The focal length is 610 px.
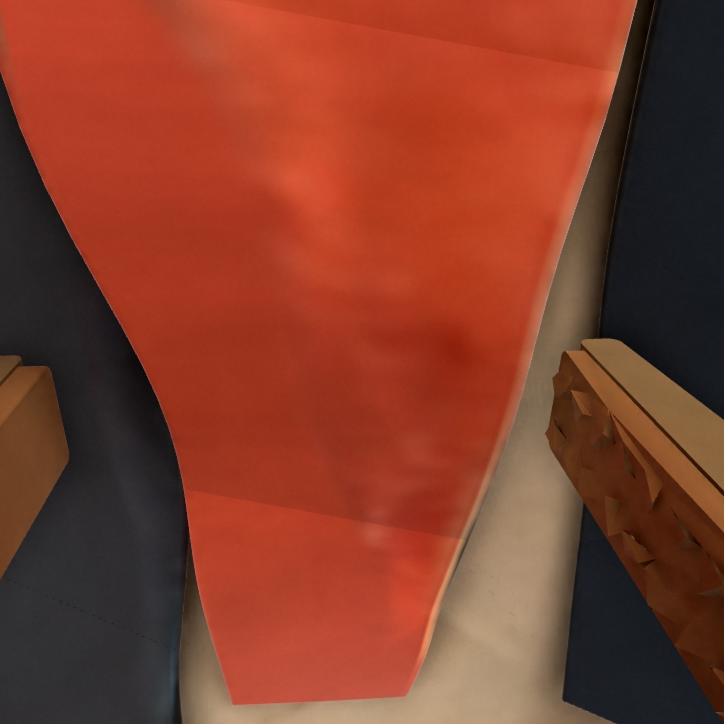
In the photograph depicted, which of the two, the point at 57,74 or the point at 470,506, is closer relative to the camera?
the point at 57,74

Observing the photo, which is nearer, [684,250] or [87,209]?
[87,209]

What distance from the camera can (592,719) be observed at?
11.8cm

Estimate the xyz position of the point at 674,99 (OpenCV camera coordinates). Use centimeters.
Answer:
(3.2, -2.7, 6.4)

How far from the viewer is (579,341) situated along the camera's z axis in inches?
3.21

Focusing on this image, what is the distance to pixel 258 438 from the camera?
0.062 metres

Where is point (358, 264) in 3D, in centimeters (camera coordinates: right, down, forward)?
(0.0, -0.8, 4.9)

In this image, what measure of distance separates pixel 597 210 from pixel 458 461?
0.113ft

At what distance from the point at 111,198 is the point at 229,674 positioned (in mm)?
82

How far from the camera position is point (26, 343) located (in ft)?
0.235

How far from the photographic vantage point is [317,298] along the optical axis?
51 millimetres

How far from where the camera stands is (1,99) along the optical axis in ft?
0.192

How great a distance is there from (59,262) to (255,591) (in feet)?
0.159

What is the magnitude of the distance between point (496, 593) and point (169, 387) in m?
0.069

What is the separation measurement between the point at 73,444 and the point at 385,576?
1.74 inches

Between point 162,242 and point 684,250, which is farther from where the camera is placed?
point 684,250

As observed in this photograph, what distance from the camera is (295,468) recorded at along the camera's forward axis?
6.5cm

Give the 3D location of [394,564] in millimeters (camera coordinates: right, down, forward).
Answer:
(4, 25, 78)

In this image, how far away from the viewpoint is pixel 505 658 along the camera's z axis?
10.9cm

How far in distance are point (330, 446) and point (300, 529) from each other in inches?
0.59

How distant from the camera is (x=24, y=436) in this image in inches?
2.22
